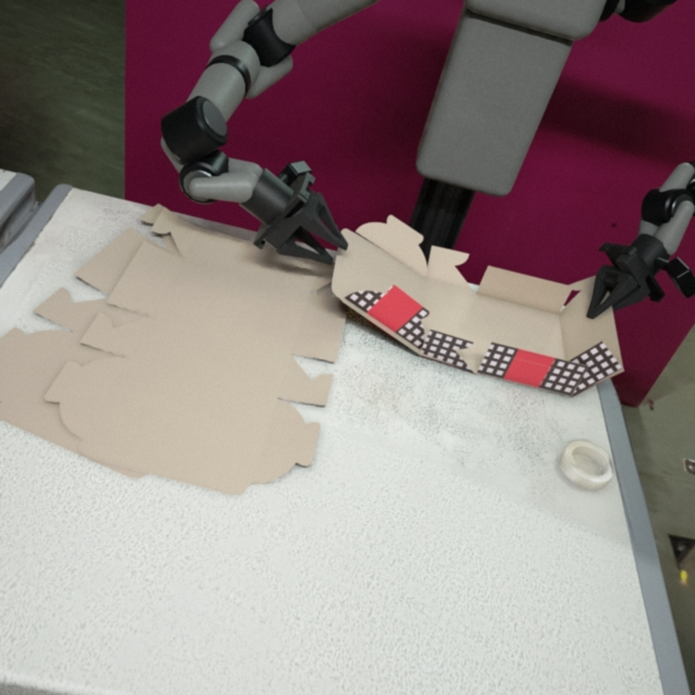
Can you tell how far the short hollow cylinder at 574,463 is from the camera?
The short hollow cylinder at 574,463 sits 87.4 centimeters from the camera.

Where along the depth axis is pixel 83,184, counting from the camera?
Relative to the camera, pixel 83,184 sits at a depth of 259.3 centimeters.

Between pixel 400,94 and the cardboard blank at 161,400, which is further from where the shot was taken?
Comparing pixel 400,94 and the cardboard blank at 161,400, the more distant object is pixel 400,94.

Camera distance of pixel 636,155?
From the lens, pixel 636,155 is about 182.5 centimeters away.

